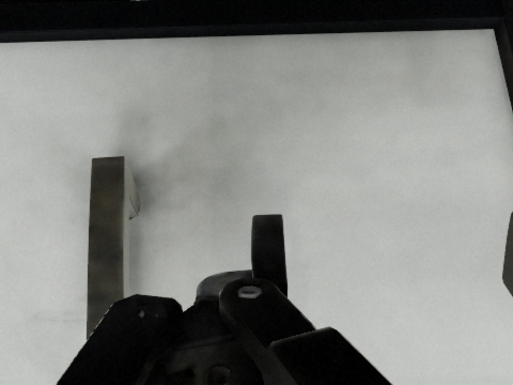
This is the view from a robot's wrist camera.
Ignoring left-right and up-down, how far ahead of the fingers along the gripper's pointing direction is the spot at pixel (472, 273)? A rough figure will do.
Around 6 centimetres

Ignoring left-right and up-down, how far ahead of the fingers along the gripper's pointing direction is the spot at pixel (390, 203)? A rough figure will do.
Around 8 centimetres

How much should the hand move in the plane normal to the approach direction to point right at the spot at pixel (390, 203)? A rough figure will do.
2 centimetres to the right and 2 centimetres down

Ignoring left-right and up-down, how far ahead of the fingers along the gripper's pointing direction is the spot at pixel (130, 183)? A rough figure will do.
Around 6 centimetres

